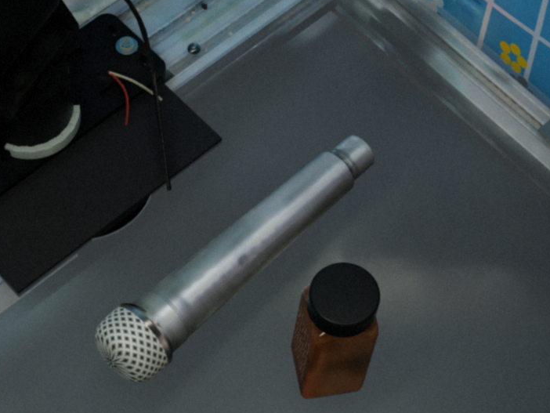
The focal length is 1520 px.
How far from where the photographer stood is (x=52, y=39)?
1003 millimetres

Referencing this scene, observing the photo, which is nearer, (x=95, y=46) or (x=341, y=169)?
(x=341, y=169)

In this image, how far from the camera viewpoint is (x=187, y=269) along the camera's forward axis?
3.171ft

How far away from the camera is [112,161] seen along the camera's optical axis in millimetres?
1048

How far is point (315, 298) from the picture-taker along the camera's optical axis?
894 millimetres

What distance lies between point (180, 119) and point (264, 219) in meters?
0.12

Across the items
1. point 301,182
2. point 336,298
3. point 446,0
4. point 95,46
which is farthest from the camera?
point 446,0

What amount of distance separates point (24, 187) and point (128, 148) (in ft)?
0.25

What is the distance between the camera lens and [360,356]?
925 mm

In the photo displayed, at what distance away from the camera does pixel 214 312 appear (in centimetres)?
97.2

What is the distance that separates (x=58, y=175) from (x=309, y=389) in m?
0.23

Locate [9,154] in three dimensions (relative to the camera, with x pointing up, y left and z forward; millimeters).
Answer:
(35, 182, 1039)

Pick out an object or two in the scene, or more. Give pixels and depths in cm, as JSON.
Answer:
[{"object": "silver microphone", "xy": [137, 349], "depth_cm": 93.1}]

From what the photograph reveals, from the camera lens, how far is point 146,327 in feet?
3.07

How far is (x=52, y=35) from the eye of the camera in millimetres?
1005

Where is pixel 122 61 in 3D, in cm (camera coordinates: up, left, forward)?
(10.4, 10.9, 108.3)

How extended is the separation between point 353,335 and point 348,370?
0.161ft
